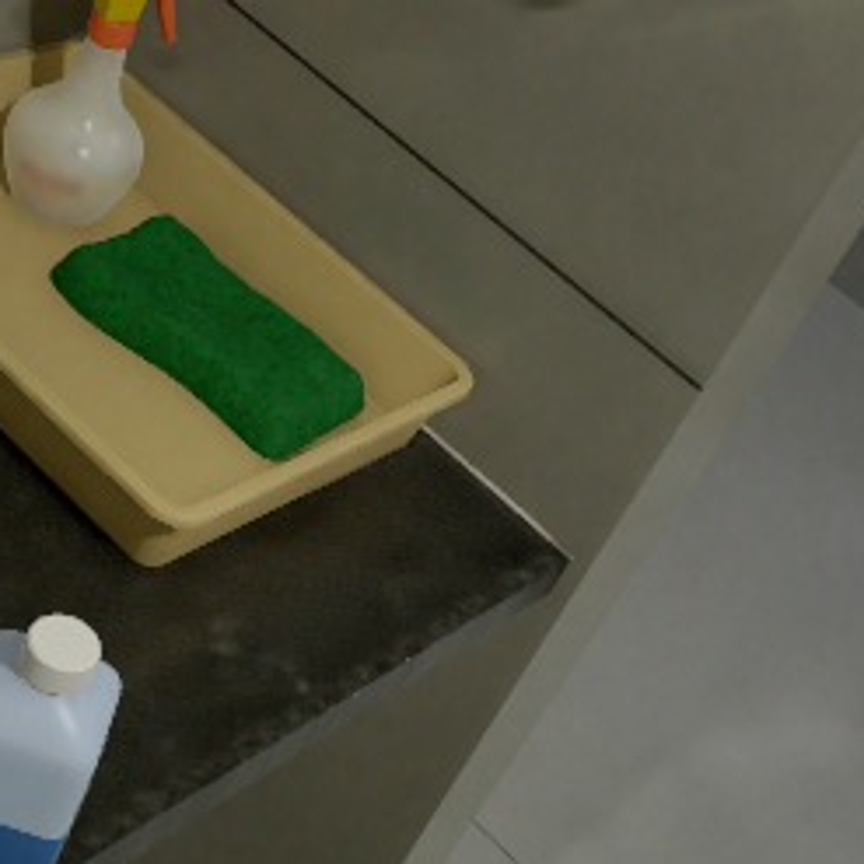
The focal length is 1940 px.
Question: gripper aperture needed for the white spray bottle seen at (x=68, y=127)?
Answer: 9.1 cm

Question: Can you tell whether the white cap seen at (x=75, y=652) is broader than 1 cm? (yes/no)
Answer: yes

